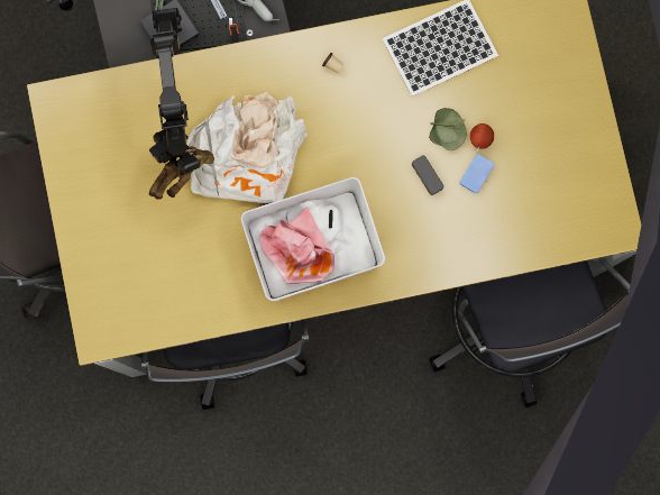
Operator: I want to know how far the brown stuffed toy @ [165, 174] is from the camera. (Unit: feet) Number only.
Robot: 14.3
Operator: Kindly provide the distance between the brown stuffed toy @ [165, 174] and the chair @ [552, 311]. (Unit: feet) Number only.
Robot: 4.5
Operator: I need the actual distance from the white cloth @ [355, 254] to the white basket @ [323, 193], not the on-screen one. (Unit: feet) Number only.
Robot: 0.7
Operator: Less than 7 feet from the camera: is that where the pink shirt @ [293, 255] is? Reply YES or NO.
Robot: NO
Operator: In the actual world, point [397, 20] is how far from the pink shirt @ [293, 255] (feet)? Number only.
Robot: 2.8
